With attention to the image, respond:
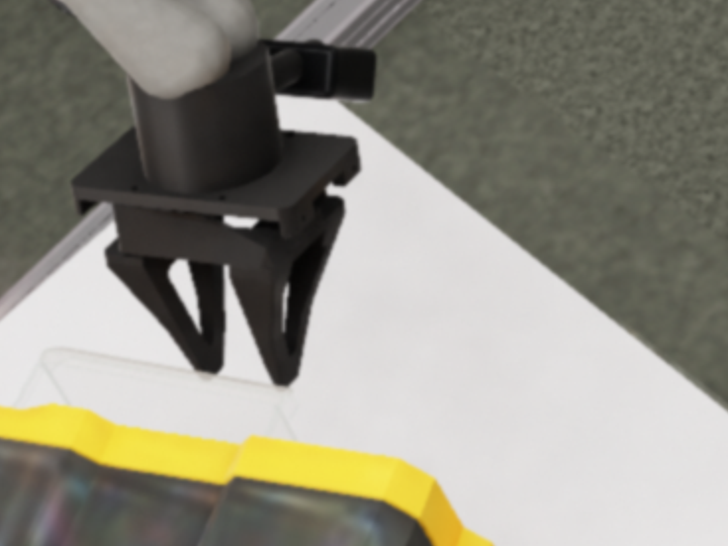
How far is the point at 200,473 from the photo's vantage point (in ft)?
3.784

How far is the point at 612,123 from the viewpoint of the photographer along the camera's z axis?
237.6cm

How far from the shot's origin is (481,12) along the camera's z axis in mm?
2481

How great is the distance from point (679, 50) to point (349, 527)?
1329 mm

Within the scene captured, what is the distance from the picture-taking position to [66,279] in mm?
1644

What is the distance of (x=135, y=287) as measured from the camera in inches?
53.30

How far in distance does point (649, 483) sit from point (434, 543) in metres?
0.350

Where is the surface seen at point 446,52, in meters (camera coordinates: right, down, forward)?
(0.061, -0.164, 2.469)

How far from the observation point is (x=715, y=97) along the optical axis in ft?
7.739

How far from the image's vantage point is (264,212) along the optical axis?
1300 millimetres

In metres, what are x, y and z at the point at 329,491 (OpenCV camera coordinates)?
(-0.012, 0.073, 1.122)

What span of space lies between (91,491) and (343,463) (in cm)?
9.8

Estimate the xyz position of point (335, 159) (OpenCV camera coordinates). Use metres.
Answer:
(-0.011, -0.045, 1.329)

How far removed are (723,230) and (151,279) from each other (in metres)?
1.000

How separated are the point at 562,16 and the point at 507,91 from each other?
75 millimetres

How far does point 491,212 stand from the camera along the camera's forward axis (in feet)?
7.761

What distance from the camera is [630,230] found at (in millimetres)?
2315
